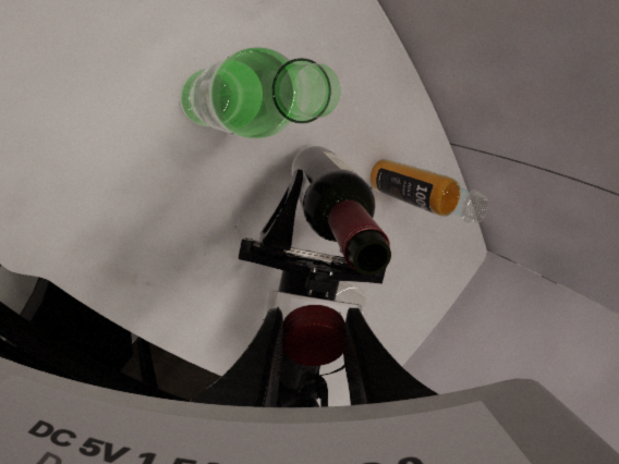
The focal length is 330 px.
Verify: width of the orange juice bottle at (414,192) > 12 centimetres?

no

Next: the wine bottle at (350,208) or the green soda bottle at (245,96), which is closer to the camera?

Should be the green soda bottle.

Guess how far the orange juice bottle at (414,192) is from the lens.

41.4 centimetres.

